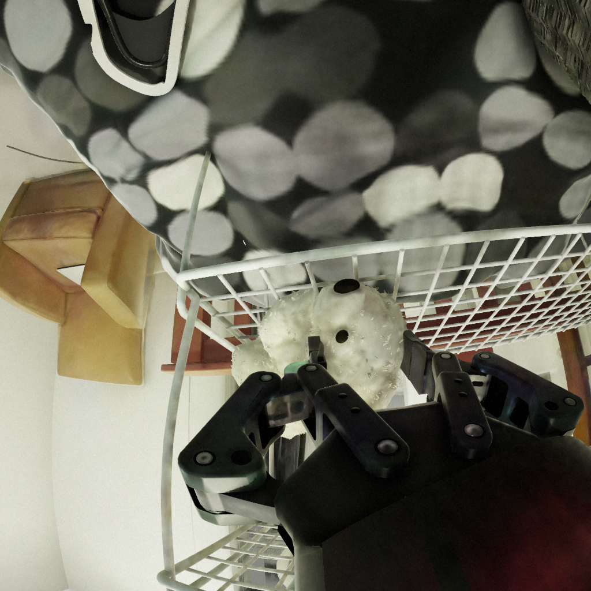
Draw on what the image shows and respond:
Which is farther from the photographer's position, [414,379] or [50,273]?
[50,273]

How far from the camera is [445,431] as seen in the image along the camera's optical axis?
0.076m

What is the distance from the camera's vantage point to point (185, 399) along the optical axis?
1372mm

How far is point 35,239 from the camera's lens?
0.891 m

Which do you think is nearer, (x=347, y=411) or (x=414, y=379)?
(x=347, y=411)

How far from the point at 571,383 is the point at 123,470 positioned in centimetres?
198.2

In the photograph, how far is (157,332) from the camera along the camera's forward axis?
1.571 m

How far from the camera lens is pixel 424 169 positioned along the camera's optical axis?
27.4cm

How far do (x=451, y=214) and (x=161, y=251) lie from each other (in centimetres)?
55.5

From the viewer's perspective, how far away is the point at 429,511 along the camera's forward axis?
0.031 meters

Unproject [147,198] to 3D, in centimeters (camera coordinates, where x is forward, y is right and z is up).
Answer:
(31.7, -17.8, 11.6)

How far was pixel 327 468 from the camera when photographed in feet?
0.224

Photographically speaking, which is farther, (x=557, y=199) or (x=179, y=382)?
(x=557, y=199)

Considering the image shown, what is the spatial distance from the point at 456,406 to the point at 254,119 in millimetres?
247

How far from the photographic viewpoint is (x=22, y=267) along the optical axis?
1.004 metres

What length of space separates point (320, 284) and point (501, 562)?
0.574 ft

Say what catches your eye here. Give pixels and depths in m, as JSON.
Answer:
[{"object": "black hanger", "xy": [148, 49], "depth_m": 0.146}, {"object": "white wire shelf rack", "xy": [426, 240], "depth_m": 0.152}, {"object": "white hanger", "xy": [108, 64], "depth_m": 0.143}]

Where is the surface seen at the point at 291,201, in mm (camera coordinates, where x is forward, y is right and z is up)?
(309, -4, 100)
